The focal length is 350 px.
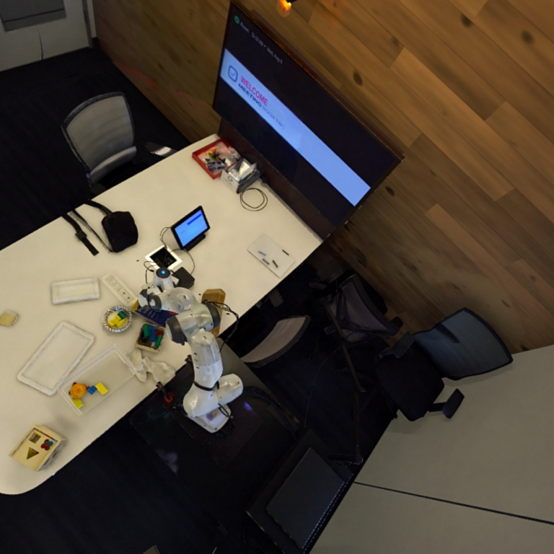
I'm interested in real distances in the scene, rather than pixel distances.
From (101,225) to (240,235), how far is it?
877 millimetres

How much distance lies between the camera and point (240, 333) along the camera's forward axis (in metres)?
2.442

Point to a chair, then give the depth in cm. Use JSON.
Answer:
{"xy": [112, 126], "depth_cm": 237.8}

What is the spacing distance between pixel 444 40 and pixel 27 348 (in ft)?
8.416

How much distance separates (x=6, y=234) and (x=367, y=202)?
8.928 feet

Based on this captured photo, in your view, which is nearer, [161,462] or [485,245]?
[485,245]

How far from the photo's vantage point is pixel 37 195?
2.881 meters

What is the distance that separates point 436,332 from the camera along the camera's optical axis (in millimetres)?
2547

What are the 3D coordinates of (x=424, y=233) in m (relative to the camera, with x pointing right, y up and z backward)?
(1.006, 0.298, -2.411)

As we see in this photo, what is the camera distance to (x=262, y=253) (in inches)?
96.47

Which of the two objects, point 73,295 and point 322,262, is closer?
point 73,295

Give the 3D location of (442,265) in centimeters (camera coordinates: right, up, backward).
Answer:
(115.6, 7.8, -246.9)

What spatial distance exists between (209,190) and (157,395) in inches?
56.65

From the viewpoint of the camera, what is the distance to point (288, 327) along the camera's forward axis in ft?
7.184

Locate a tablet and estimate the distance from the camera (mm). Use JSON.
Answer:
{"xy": [183, 228], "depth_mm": 2181}

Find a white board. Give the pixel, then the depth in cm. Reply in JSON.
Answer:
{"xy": [280, 256], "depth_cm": 250.3}

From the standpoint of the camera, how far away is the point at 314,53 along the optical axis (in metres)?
2.177

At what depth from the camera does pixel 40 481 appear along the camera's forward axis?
5.269 feet

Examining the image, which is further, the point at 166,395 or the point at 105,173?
the point at 105,173

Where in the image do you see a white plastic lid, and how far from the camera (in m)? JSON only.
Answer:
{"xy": [60, 358], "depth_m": 1.817}

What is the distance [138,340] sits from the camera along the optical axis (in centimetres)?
197.5

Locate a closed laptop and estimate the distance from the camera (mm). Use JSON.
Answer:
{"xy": [312, 485], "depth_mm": 1722}
